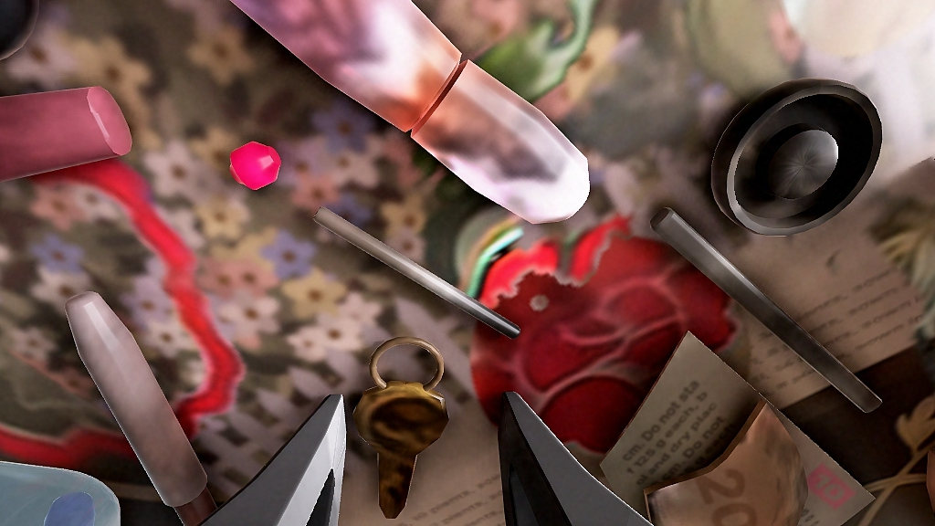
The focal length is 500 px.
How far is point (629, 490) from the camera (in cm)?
11.9
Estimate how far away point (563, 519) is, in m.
0.066
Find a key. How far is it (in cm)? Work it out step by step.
Position in the image: (389, 412)
Edge pixels: (353, 411), (438, 439)
Size in the image = √((438 − 353)² + (439 − 411)²) = 89 px
Real size ≈ 2.0 cm
Distance = focal length × real size / size in the image = 500 × 2.0 / 89 = 11.2 cm
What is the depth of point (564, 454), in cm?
8.2
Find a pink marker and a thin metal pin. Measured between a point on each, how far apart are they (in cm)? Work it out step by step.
Pink marker: pixel (26, 120), depth ≈ 6.9 cm
Thin metal pin: pixel (328, 223), depth ≈ 8.4 cm
Offset in the image plane ≈ 4.0 cm
Depth offset = 8.4 − 6.9 = 1.5 cm
Straight-line distance = √(offset in the image plane² + depth offset²) = √(4.0² + 1.5²) = 4.3 cm
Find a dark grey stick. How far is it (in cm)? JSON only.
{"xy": [696, 256], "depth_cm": 9.2}
